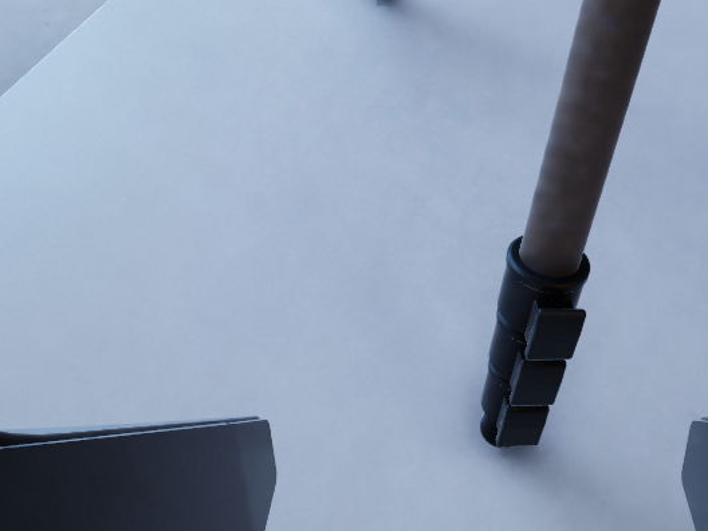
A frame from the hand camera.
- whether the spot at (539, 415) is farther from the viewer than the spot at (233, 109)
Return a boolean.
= false
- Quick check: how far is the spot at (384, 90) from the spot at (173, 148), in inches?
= 3.9
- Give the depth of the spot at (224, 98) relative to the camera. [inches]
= 16.1
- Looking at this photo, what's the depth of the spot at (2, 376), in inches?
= 13.3
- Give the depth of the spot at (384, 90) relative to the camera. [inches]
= 16.1
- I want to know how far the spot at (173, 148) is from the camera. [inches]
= 15.5
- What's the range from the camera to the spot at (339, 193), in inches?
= 14.8
